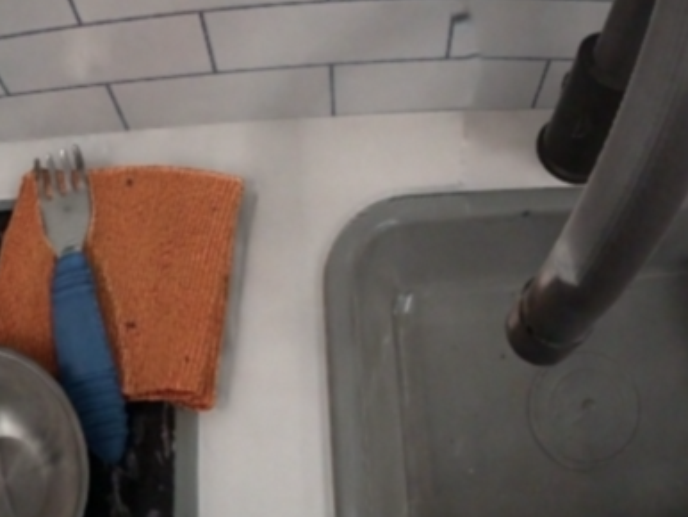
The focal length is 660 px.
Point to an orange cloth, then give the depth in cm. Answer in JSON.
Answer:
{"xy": [143, 223], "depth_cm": 26.8}

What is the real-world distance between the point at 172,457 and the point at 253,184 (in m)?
0.12

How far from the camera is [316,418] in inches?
9.70

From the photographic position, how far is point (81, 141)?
11.88 inches

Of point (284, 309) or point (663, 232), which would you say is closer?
point (663, 232)

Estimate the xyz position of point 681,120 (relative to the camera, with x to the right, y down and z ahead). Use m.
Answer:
(0.061, -0.024, 0.106)

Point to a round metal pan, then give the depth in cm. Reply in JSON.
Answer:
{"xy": [29, 467], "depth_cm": 22.9}

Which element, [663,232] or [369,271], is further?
[369,271]

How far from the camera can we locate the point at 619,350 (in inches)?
12.71

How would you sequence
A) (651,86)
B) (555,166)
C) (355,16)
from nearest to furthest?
(651,86)
(355,16)
(555,166)

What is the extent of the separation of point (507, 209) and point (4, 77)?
23.1 centimetres

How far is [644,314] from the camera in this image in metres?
0.33

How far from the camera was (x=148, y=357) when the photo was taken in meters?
0.24

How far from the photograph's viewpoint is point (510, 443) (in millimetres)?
304

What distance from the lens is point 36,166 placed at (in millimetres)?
275

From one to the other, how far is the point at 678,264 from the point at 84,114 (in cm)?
32.2

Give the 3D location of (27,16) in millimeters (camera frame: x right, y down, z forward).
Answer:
(-126, -95, 230)

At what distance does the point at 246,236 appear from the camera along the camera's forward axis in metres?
0.28

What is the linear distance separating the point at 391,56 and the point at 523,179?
8.2 centimetres

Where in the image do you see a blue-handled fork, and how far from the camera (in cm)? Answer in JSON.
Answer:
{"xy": [73, 303], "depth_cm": 23.9}
